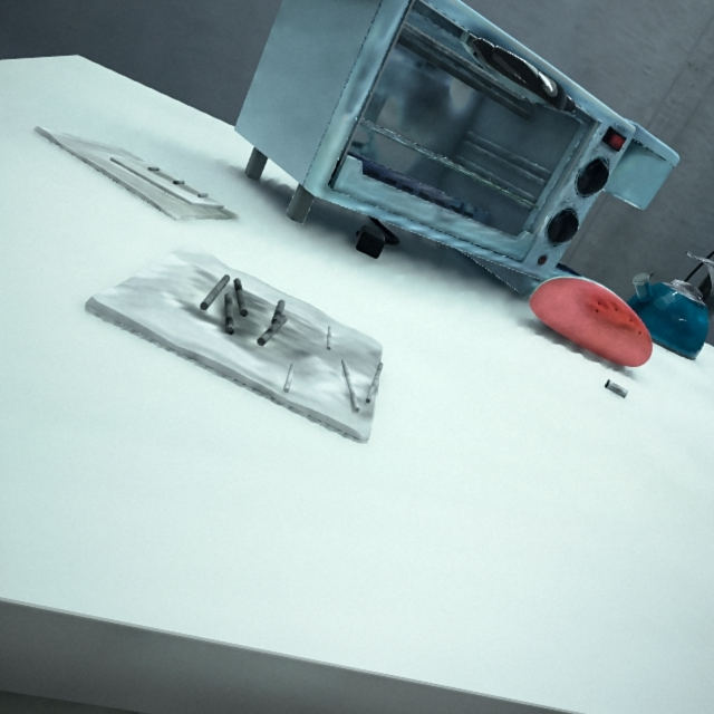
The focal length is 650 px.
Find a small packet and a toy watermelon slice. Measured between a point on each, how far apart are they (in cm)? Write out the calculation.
Small packet: at (170, 198), depth ≈ 42.4 cm
Toy watermelon slice: at (618, 330), depth ≈ 59.2 cm
Offset across the image ≈ 37.1 cm
Depth offset = 59.2 - 42.4 = 16.8 cm
Total distance = √(offset across the image² + depth offset²) = √(37.1² + 16.8²) = 40.7 cm
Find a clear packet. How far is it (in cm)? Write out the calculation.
Pixel: (270, 358)
Edges: (137, 274), (378, 391)
Size in the image = √((378 - 137)² + (391 - 274)²) = 268 px
Actual size ≈ 11.9 cm
Distance = focal length · actual size / size in the image = 650 · 11.9 / 268 = 28.9 cm
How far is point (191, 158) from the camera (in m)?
0.59
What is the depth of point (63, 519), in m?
0.15
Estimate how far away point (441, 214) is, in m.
0.58
